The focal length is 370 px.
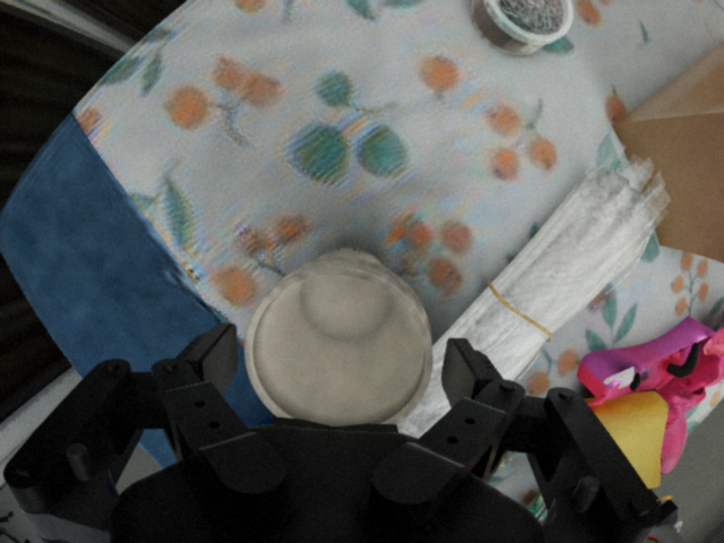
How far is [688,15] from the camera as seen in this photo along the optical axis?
0.179 metres

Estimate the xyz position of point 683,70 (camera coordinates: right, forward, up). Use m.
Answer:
(0.267, 0.193, 0.167)

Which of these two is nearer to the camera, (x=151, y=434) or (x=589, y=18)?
(x=589, y=18)

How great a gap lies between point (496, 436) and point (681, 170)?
0.706 ft

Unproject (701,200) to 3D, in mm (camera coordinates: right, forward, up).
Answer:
(214, 162, 45)

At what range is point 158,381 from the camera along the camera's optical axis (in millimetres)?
89

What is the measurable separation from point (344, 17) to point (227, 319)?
204 mm

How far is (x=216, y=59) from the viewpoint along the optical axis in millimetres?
194

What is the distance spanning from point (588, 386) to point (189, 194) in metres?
0.310

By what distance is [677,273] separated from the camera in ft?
0.770

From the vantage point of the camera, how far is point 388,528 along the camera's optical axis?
0.172ft

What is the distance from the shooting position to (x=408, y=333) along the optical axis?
176 millimetres

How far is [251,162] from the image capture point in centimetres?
21.0

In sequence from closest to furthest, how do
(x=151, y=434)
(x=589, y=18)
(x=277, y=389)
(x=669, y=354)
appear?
(x=277, y=389) < (x=589, y=18) < (x=669, y=354) < (x=151, y=434)

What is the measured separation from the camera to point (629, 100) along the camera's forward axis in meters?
0.202

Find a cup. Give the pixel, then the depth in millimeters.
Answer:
(315, 334), 215 millimeters

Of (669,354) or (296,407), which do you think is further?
(669,354)

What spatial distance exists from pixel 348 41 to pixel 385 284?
15.8cm
